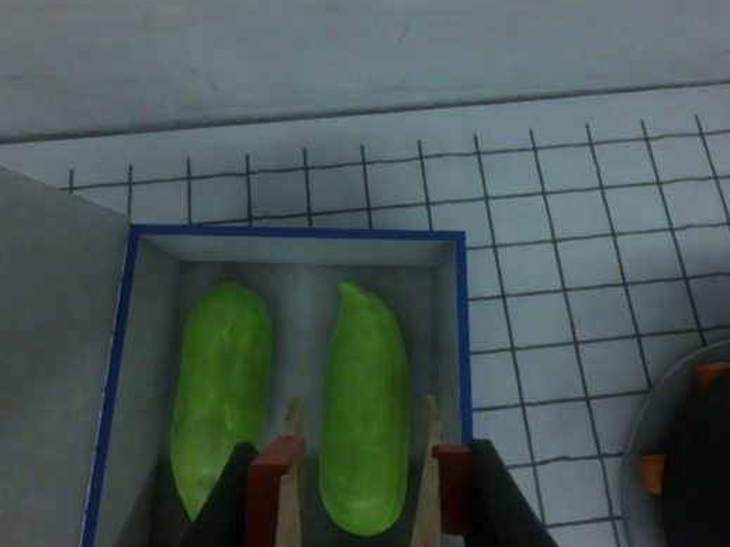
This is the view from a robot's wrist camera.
1. I need the actual distance from the surface at <145, 6> to the surface at <696, 241>, not the on-screen one. I need it in mm. Tell me briefly.
Roughly 427 mm.
2. What's the spatial distance between the surface at <542, 221> and the surface at <228, 267> (mm)? Tell me briefly.
It's about 242 mm.
3. Let me know the depth of the surface at <145, 6>. I need it in mm. Tell me briefly.
263 mm, roughly.
4. Say how far the surface at <362, 135> is from the surface at <113, 440>. I need it in mm. Tell me briefly.
approx 276 mm
